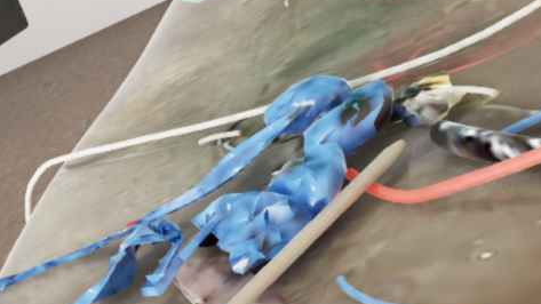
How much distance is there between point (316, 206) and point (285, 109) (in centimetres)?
7.2

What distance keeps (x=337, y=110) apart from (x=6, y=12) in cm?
22.0

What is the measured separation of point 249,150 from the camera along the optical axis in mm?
307

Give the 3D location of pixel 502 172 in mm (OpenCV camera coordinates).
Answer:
(58, 5, 224)

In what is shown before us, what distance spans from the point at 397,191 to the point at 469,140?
24 mm

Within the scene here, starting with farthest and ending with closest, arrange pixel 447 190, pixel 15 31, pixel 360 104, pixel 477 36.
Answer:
pixel 15 31 → pixel 477 36 → pixel 360 104 → pixel 447 190

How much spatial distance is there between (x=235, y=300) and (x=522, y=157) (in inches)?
3.12

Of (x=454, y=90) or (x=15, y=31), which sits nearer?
(x=454, y=90)

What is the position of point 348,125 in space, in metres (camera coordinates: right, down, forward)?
(0.024, -0.008, 0.284)

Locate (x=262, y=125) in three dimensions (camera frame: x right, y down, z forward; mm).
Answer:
(-3, -10, 350)

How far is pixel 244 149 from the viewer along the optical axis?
30.8 centimetres

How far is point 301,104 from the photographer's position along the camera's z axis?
1.035ft

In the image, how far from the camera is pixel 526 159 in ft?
0.720

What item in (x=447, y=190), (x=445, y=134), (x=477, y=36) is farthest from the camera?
(x=477, y=36)

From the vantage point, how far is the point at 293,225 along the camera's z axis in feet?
0.828

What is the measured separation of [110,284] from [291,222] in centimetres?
6.8

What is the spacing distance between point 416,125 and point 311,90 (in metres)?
0.044

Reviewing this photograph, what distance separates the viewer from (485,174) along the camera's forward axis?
0.746 feet

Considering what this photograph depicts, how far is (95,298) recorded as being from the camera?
0.928 ft

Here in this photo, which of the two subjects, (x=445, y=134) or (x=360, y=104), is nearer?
(x=445, y=134)

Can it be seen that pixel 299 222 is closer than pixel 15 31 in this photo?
Yes

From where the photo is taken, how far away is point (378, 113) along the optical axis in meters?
0.288

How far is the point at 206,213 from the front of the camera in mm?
278
